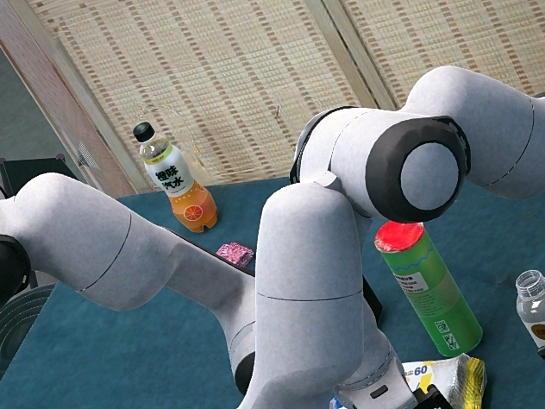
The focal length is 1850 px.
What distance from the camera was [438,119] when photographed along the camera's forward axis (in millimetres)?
1853

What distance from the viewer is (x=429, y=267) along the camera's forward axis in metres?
2.41

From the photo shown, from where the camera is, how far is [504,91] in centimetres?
193.0

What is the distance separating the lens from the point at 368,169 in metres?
1.82

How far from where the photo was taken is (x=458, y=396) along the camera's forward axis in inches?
93.97

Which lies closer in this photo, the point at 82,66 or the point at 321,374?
the point at 321,374

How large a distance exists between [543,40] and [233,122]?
0.55m

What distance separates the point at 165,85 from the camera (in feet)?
10.04

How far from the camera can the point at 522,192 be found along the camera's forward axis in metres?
1.97

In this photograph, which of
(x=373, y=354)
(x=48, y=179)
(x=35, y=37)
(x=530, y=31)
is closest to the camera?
(x=48, y=179)

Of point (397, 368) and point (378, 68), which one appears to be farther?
point (378, 68)

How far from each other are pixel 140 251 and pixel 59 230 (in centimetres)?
9.6

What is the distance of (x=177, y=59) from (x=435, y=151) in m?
1.25

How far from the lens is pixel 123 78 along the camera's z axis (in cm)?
306.9

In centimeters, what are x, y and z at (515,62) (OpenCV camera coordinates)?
(37.7, -22.0, 287.5)

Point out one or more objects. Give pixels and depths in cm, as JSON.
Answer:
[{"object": "green chip can", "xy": [440, 290], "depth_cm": 243.0}, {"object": "orange drink bottle", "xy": [155, 157], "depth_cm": 292.1}]

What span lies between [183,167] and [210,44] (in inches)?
8.10

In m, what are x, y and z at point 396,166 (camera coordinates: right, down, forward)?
(0.121, -0.037, 1.805)
